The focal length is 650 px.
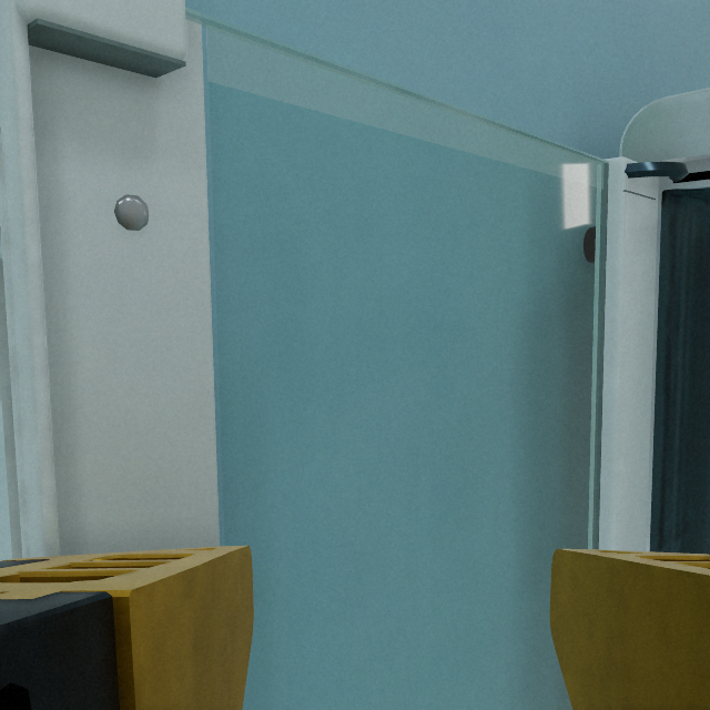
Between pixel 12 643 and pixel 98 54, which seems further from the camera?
pixel 98 54

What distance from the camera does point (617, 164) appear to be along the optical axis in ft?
0.730

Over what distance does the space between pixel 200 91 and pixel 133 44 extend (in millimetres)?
17

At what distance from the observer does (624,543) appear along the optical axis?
24.2 centimetres

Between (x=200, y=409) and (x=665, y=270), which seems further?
(x=665, y=270)

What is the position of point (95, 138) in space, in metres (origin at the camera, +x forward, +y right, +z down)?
(0.091, -0.036, -0.030)

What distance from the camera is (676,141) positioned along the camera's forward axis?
0.234 m

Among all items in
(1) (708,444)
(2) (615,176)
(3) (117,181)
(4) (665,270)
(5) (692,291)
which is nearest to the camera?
(3) (117,181)

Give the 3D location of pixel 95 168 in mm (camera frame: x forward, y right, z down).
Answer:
(91, -36, -26)

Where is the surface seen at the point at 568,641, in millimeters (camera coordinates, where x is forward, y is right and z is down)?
(96, 31, 42)

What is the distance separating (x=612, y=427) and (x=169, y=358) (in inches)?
7.02

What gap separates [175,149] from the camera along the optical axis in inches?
3.96

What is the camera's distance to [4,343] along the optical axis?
0.371ft

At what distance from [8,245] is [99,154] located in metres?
0.018

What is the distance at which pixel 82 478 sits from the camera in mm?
93

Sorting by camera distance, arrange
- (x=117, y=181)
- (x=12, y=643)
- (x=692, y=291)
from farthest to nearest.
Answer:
(x=692, y=291) → (x=117, y=181) → (x=12, y=643)

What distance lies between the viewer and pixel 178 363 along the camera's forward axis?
0.103 m

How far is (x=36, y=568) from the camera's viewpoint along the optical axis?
65 millimetres

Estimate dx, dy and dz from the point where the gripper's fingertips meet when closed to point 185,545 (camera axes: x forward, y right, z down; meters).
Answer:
(0.001, -0.035, -0.008)

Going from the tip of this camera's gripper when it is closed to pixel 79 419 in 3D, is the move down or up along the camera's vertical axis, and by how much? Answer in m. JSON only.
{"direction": "up", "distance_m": 0.030}

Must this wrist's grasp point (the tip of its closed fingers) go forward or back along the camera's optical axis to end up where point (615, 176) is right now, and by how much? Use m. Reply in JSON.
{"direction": "forward", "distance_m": 0.118}

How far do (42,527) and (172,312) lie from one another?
1.42 inches

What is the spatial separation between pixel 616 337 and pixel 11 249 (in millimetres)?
198

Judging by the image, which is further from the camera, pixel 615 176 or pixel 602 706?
pixel 615 176

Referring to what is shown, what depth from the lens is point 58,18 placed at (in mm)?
79

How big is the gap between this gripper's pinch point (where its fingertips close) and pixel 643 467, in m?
0.182

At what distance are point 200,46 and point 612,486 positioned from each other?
0.199 meters
